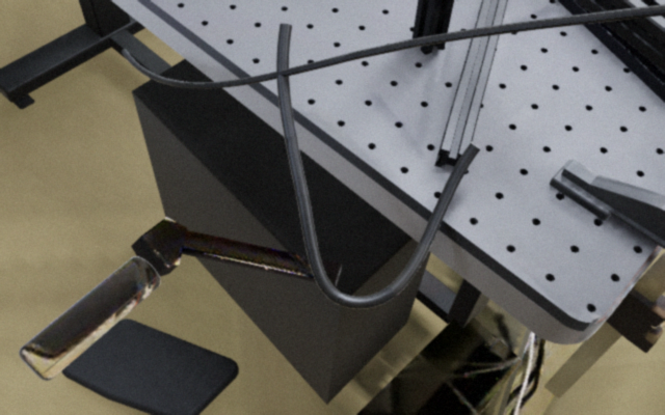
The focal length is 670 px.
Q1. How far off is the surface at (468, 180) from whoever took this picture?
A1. 46.5 cm, roughly.

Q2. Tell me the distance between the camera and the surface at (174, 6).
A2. 55.1 cm or so.

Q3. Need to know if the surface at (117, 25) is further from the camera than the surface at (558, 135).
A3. yes

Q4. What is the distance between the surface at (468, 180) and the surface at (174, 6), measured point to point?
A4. Around 28.1 cm, point to point.

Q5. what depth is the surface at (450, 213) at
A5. Maybe 44.8 cm.

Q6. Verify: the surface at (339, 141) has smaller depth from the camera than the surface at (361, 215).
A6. yes

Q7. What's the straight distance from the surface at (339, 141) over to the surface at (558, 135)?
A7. I'd say 16.3 cm.

